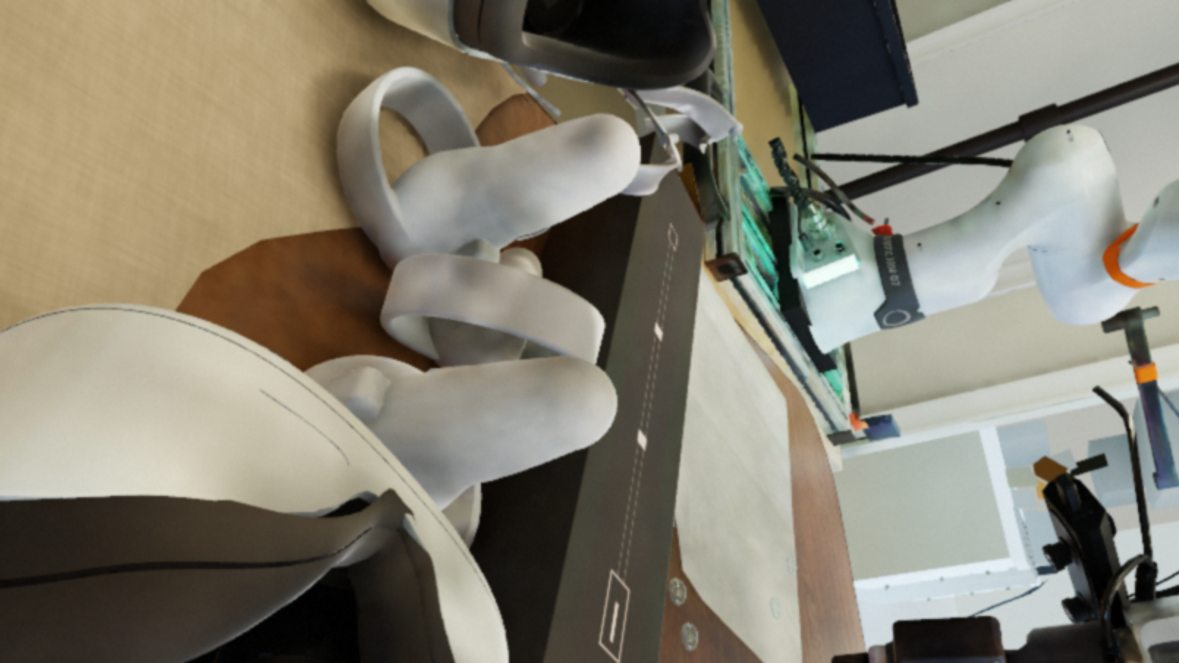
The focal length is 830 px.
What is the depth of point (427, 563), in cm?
21.5
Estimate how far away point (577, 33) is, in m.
0.497
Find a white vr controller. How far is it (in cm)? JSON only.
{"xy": [544, 173], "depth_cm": 33.7}
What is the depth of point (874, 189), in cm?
155.8
